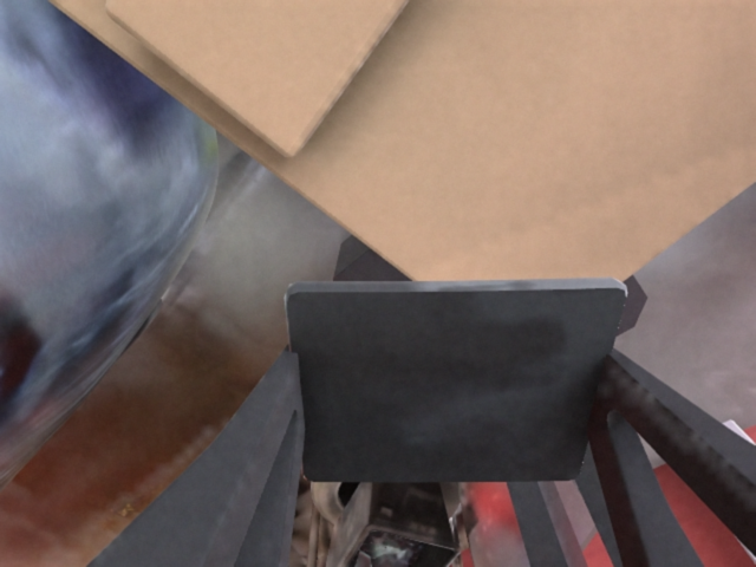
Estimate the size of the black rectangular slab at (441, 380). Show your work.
True size ≈ 6.8 cm
Endpoints: (300, 383), (599, 378)
Apparent size = sqrt((599 - 300)^2 + (383 - 378)^2) = 299 px
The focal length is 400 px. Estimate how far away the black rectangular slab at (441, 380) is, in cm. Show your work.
Depth = focal length * true size / apparent size = 400 * 6.8 / 299 = 9.1 cm
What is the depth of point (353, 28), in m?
0.14
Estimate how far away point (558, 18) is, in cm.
16.3
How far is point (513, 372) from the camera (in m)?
0.09
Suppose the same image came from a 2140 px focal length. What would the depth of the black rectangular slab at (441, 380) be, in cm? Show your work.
Depth = focal length * true size / apparent size = 2140 * 6.8 / 299 = 48.7 cm
